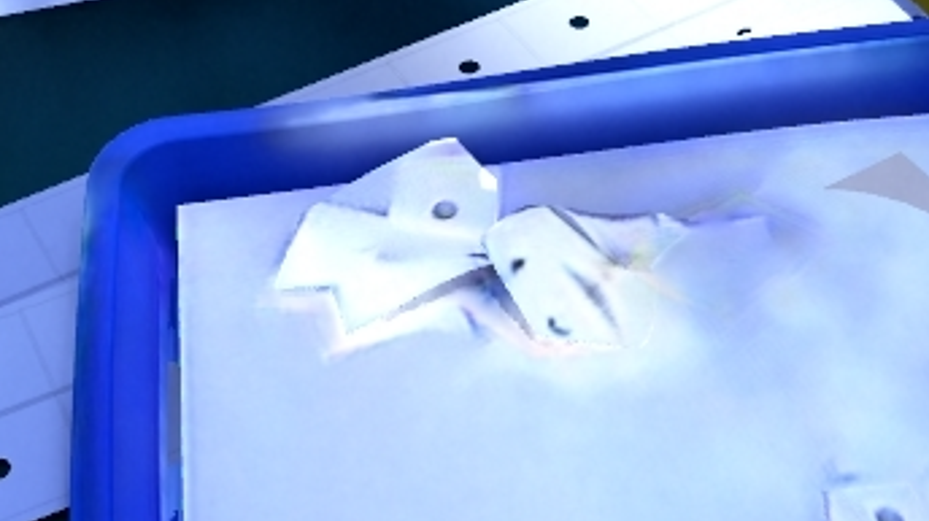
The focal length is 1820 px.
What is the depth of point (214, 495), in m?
0.517
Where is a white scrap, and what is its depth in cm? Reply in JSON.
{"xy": [414, 252], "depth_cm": 57.6}
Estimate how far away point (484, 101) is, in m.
0.608
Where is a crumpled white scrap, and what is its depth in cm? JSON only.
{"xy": [600, 303], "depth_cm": 55.4}
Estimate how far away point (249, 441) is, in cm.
53.0
